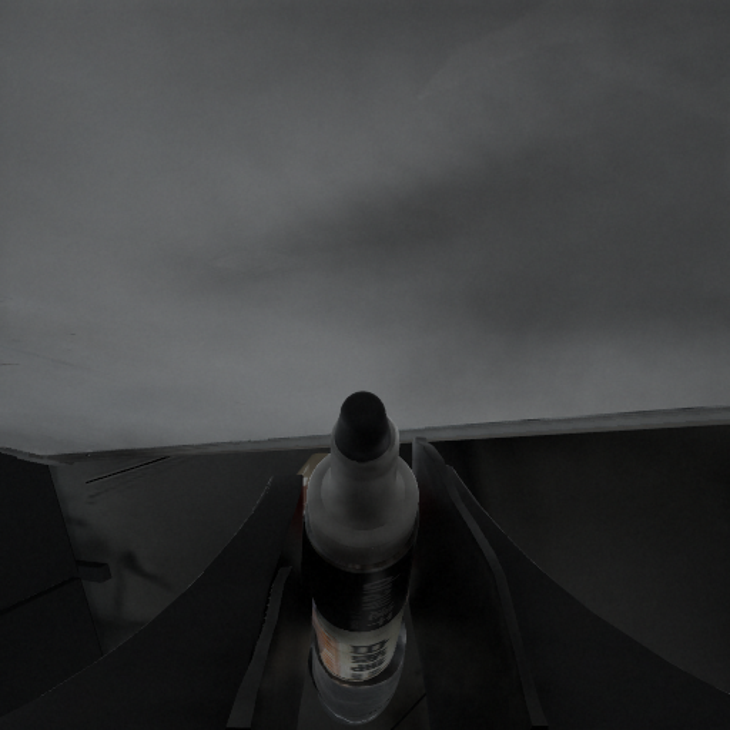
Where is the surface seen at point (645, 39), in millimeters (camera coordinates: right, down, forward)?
(39, -45, 112)

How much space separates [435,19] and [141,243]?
0.364 ft

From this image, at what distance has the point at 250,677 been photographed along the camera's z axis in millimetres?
63

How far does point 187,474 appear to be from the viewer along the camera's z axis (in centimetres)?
168.2

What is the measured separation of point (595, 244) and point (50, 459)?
520 mm

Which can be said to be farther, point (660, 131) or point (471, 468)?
point (471, 468)

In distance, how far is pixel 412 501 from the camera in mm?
94

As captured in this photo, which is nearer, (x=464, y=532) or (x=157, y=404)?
(x=464, y=532)

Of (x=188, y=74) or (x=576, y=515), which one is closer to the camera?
(x=188, y=74)

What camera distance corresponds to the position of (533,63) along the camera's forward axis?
0.119 meters

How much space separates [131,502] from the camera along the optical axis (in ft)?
6.090

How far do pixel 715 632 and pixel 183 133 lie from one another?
1.051 meters

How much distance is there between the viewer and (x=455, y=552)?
0.090m

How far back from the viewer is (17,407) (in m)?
0.429

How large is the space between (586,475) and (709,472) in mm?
161

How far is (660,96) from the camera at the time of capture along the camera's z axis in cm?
12.3

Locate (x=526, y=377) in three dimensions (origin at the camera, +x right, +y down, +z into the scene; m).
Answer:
(0.054, 0.004, 0.267)
